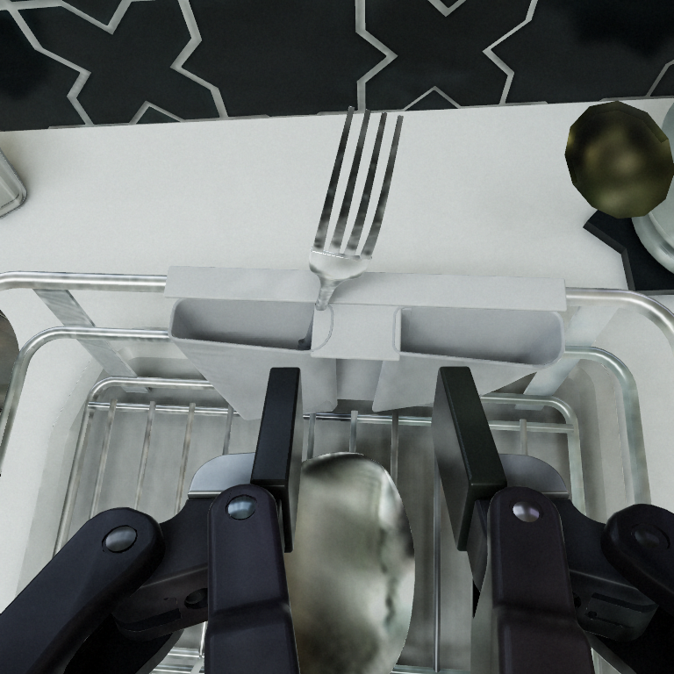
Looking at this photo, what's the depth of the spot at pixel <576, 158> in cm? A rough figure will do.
22cm
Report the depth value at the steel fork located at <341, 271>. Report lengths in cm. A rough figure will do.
19cm
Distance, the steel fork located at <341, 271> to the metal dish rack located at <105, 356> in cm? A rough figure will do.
18cm
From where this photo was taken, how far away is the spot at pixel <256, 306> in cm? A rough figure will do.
24cm
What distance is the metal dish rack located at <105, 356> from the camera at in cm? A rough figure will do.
31cm
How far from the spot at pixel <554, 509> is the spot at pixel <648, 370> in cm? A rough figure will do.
30cm
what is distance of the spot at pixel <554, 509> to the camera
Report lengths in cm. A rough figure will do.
9cm
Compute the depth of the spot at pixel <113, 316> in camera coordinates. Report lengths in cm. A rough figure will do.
38cm
